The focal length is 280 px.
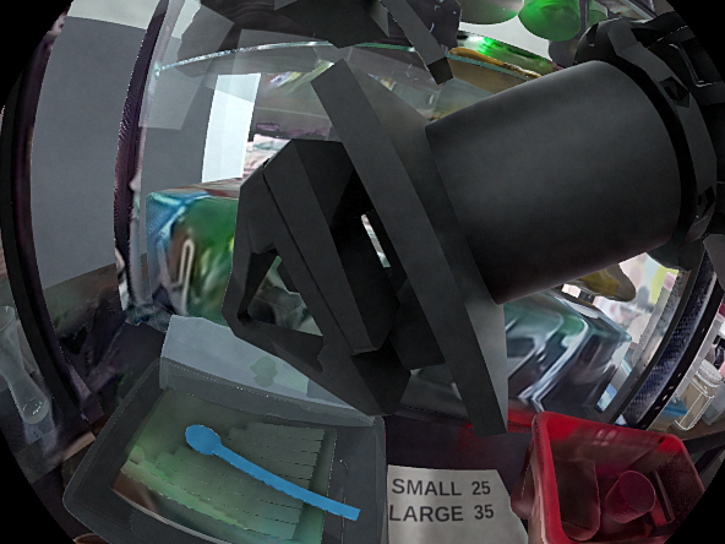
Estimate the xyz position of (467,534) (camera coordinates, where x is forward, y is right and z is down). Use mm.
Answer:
(114, 67, 174)

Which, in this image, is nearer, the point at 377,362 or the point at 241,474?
the point at 377,362

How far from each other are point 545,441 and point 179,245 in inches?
12.55

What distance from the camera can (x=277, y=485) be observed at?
0.11 metres

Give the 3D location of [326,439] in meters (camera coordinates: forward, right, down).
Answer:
(0.159, -0.024, 0.111)

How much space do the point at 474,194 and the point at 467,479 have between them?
0.700 ft

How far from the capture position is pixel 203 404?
0.16 meters

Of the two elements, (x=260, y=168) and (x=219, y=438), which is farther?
(x=219, y=438)

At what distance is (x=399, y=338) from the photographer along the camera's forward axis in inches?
2.68

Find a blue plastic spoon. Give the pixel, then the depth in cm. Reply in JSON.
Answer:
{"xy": [213, 446], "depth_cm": 12.5}

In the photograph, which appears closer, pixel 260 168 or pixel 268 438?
pixel 260 168

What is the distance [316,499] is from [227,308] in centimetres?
11.2

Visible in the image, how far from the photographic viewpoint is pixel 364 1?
0.06m

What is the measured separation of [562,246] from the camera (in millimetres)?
46

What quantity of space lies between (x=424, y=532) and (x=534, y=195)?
0.20 metres

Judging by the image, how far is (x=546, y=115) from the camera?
41 millimetres

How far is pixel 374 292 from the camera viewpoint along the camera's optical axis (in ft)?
0.20

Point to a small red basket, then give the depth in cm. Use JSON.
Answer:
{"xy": [608, 441], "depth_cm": 13.7}

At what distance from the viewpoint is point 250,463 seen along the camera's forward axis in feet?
0.40
